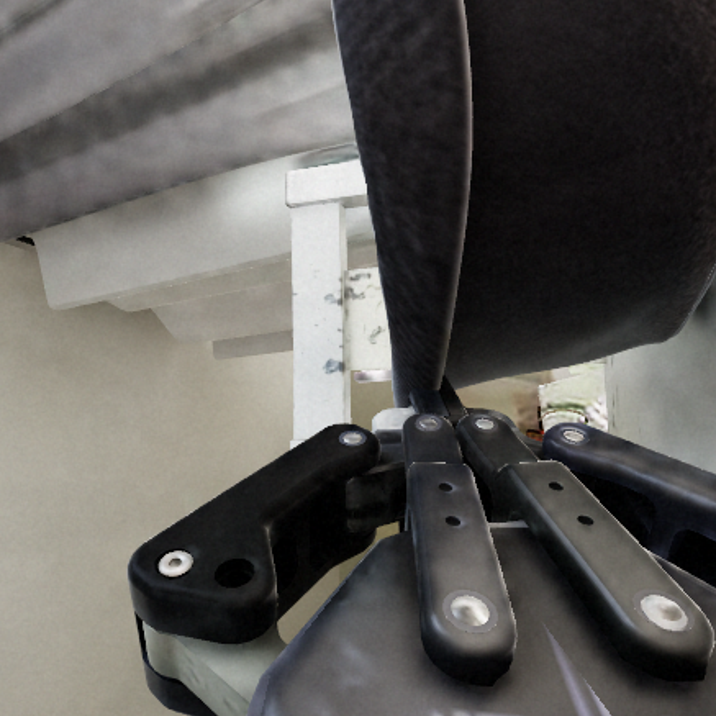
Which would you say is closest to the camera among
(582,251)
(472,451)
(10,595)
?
(472,451)

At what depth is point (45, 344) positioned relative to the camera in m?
1.762

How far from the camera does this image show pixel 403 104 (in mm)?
106

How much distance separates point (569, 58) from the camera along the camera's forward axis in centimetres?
11.9

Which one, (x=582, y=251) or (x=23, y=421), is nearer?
(x=582, y=251)

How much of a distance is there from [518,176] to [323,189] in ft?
1.130

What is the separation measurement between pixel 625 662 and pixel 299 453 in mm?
65

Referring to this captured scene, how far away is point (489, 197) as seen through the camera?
0.406 feet

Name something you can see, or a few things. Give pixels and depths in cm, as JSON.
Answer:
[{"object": "black hat", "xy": [625, 61], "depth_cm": 12.2}]

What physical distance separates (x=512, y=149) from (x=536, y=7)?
0.102ft

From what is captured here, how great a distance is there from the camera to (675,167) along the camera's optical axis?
0.137m

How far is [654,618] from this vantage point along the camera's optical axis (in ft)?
0.243

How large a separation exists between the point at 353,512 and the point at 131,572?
5.1 cm

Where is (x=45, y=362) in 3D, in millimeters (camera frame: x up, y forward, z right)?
(-16, 1757, -1068)

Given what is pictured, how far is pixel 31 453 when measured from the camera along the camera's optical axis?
169.2 cm

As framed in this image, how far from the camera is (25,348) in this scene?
1696 mm

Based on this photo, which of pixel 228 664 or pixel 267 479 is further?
pixel 267 479

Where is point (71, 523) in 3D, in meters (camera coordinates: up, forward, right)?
(-0.566, 1.804, -0.988)
